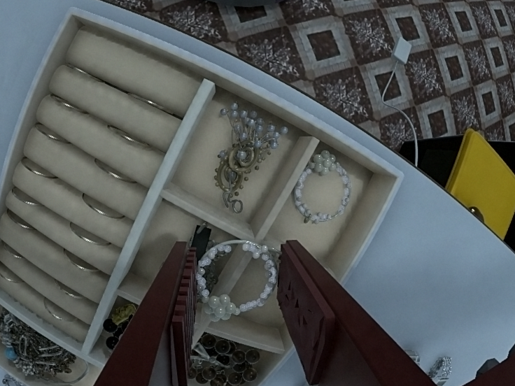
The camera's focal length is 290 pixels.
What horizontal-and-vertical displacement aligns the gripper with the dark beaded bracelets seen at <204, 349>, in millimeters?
Left: 12 mm and down: 55 mm

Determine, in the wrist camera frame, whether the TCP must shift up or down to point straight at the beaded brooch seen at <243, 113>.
Up

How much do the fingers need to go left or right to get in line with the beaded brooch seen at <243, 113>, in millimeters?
Right: 4 mm

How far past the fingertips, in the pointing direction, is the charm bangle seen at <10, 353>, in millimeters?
19 mm

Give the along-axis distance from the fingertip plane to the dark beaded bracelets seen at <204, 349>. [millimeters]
23 mm

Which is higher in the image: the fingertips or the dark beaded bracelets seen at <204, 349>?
The fingertips

